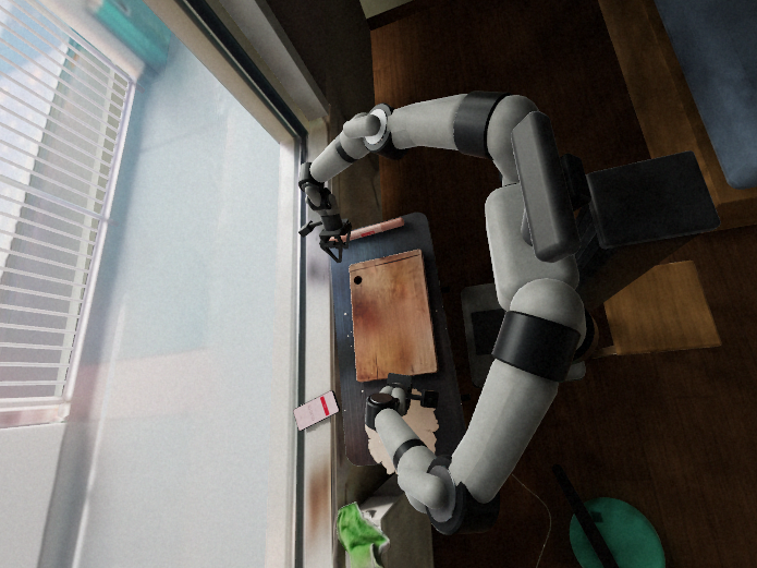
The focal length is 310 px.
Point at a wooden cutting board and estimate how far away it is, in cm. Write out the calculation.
Location: (381, 333)
Endpoints: (352, 321), (430, 310)
Apparent size = sqrt((430 - 352)^2 + (321 - 310)^2) = 79 px
Actual size: about 26.3 cm
Depth = focal length * actual size / apparent size = 310 * 26.3 / 79 = 103.2 cm
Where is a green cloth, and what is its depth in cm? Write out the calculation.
Location: (364, 548)
Endpoints: (344, 547), (385, 534)
Apparent size = sqrt((385 - 344)^2 + (547 - 534)^2) = 43 px
Actual size: about 12.0 cm
Depth = focal length * actual size / apparent size = 310 * 12.0 / 43 = 86.5 cm
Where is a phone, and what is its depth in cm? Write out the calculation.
Location: (317, 414)
Endpoints: (295, 420), (337, 400)
Apparent size = sqrt((337 - 295)^2 + (420 - 400)^2) = 47 px
Actual size: about 16.0 cm
Depth = focal length * actual size / apparent size = 310 * 16.0 / 47 = 105.5 cm
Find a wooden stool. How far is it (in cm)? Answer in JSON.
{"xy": [652, 305], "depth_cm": 107.0}
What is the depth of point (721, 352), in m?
1.317
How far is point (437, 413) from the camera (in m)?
0.916
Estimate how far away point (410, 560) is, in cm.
107.5
